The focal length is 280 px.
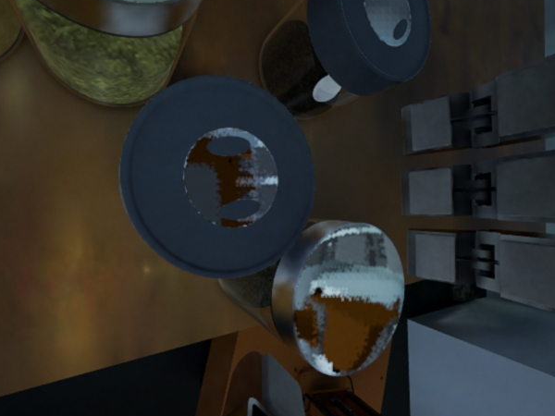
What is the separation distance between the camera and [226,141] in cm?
12.1

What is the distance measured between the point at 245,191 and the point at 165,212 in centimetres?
3.5

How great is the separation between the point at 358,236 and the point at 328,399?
0.788 meters

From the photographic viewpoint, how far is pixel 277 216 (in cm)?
13.5

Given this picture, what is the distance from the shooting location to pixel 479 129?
0.148m

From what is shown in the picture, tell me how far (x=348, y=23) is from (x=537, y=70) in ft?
0.309

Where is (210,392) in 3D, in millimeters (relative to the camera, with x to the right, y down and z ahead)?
(-176, 483, 734)

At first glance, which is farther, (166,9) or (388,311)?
(388,311)

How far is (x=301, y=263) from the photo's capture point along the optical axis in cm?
13.3

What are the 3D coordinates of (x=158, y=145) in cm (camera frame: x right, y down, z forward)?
(-4.6, -2.4, 10.8)

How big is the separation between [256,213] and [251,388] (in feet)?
0.225

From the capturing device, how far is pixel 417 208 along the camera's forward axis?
170 millimetres

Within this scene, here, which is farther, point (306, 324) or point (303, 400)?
point (303, 400)

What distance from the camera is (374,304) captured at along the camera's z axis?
0.506ft

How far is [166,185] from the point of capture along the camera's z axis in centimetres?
11.0

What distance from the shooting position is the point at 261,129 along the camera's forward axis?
0.427 ft

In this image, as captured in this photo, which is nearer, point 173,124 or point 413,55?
point 173,124
